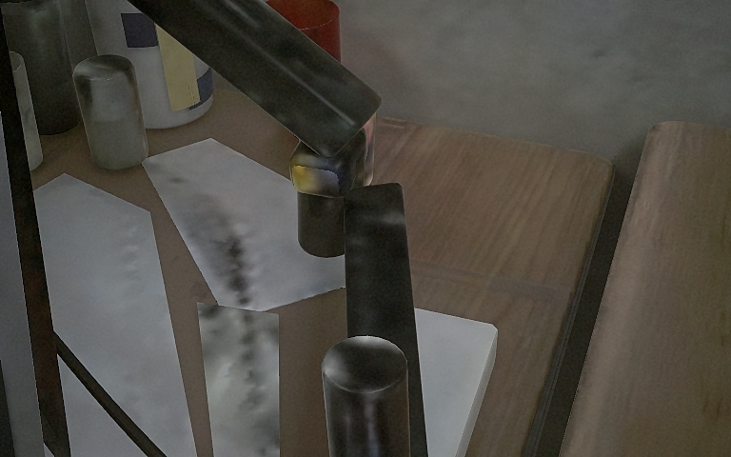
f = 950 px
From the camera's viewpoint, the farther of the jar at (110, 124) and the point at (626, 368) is the jar at (110, 124).
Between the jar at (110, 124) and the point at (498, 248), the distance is 37.1 centimetres.
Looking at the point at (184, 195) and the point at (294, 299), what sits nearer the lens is the point at (294, 299).
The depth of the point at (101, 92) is 84.9 centimetres.
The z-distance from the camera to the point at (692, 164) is 79.2 centimetres.
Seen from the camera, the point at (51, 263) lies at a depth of 78.5 centimetres.
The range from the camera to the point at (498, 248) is 79.3 centimetres.
